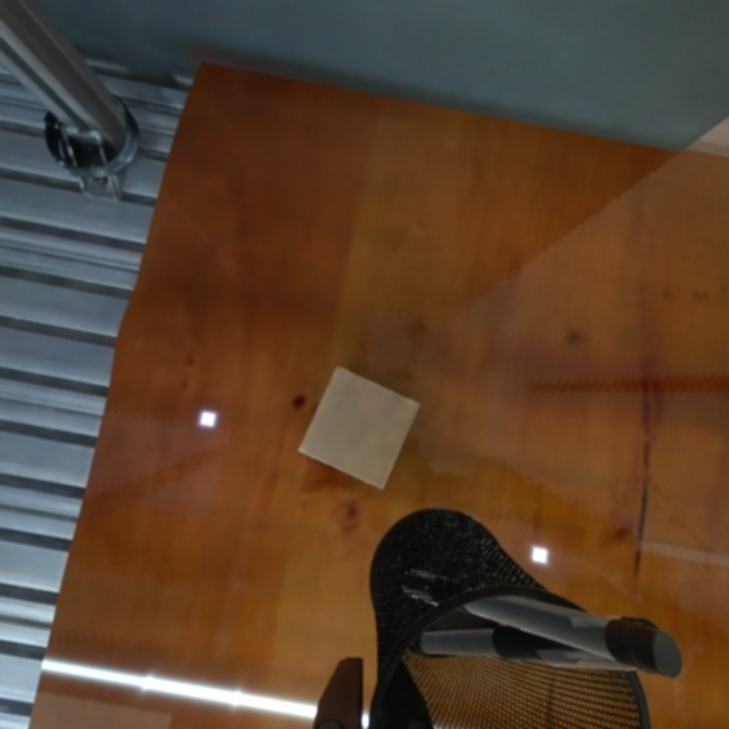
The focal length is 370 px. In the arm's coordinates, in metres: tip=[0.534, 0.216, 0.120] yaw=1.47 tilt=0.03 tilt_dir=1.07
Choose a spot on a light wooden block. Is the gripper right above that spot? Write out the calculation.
Light wooden block: at (355, 445)
Going straight down, the gripper lands at: (362, 531)
Offset right in the picture: about -0.005 m
Offset up in the picture: about 0.076 m
Picture right, in the arm's axes = (cos(yaw), sin(yaw)) = (cos(1.47), sin(1.47)) = (0.101, 0.995)
Picture up, in the arm's axes = (-sin(yaw), cos(yaw)) = (-0.995, 0.101)
Move = offset right * picture right + offset up * picture up = -0.005 * (0.101, 0.995) + 0.076 * (-0.995, 0.101) = (-0.076, 0.003) m
New position = tip + move = (0.534, 0.216) + (-0.076, 0.003) = (0.458, 0.219) m
Length of the move = sqrt((-0.076)^2 + 0.003^2) = 0.076 m
Lined up (within 0.02 m)? 0.076 >= 0.02, so no
